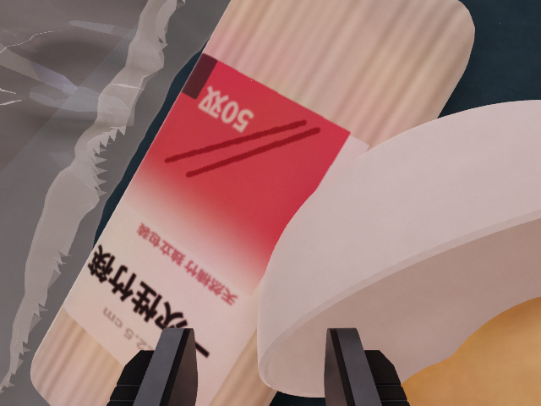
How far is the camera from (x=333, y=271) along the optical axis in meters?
0.078

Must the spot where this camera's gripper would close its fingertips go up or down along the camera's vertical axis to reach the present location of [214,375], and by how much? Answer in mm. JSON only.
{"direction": "down", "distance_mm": 23}

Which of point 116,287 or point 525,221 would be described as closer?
point 525,221

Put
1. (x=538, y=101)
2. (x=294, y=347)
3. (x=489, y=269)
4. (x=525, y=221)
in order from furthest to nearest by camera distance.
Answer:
1. (x=489, y=269)
2. (x=294, y=347)
3. (x=538, y=101)
4. (x=525, y=221)

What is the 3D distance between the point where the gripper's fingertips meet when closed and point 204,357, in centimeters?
6.5

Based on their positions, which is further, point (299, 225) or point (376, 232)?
point (299, 225)

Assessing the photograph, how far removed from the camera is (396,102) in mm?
145

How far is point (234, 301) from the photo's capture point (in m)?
0.159

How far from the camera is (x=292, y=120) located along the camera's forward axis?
157 millimetres

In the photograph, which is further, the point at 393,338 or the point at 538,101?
the point at 393,338

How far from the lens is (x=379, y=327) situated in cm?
16.7

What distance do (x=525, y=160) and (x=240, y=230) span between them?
0.106 metres

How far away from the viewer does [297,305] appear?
84mm

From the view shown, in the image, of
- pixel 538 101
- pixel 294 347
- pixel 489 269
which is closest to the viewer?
pixel 538 101

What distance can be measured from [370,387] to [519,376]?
42mm

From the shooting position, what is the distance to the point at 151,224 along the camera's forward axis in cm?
17.3

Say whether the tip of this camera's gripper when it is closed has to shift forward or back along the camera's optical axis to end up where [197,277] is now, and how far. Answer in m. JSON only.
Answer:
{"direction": "forward", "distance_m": 0.062}

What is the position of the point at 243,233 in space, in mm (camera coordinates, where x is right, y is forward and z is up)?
(-10, 160, -11)

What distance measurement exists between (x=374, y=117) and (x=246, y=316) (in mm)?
85

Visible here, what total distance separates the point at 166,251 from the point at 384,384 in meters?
0.105

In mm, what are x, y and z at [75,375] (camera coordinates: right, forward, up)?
(-83, 180, -73)

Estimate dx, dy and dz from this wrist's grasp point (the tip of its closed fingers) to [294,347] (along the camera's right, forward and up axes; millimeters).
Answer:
(10, 38, -6)

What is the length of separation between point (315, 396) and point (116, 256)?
0.319ft

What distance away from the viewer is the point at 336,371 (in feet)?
0.300

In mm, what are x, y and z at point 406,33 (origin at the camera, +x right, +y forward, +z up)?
(47, 146, 58)

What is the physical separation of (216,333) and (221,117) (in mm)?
83

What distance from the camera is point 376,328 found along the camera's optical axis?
16.6 centimetres
